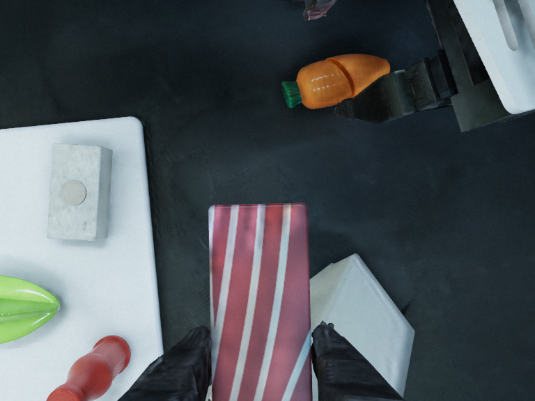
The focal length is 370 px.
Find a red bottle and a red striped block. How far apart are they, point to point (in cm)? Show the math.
Red bottle: pixel (111, 354), depth ≈ 26.5 cm
Red striped block: pixel (267, 301), depth ≈ 9.4 cm
Offset across the image ≈ 14.2 cm
Depth offset = 26.5 − 9.4 = 17.1 cm
Straight-line distance = √(offset across the image² + depth offset²) = √(14.2² + 17.1²) = 22.2 cm
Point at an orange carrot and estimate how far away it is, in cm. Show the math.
Pixel: (315, 77)
Edge pixels: (284, 97), (346, 76)
Size in the image = √((346 − 284)² + (97 − 76)²) = 65 px
True size ≈ 5.1 cm
Distance = focal length × true size ÷ size in the image = 370 × 5.1 ÷ 65 = 29.0 cm
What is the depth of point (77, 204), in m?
0.270
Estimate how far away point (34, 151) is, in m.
0.292
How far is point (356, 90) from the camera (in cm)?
27.3
